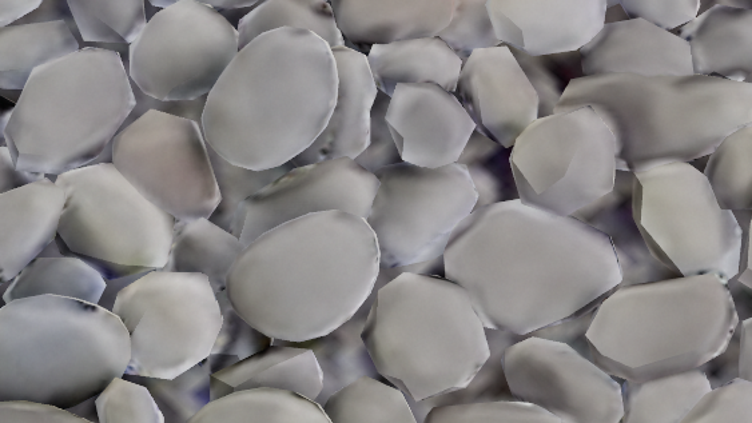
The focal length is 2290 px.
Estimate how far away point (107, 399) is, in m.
0.484
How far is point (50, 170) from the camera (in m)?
0.531
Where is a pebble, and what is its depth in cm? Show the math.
Location: (246, 98)
Opposite edges: (228, 62), (319, 135)
Size in the image = sqrt((319 - 228)^2 + (135 - 62)^2) = 117 px
Physical size ≈ 2.7 cm
Depth = focal length * physical size / size in the image = 2290 * 2.7 / 117 = 52.8 cm
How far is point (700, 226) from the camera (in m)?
0.542
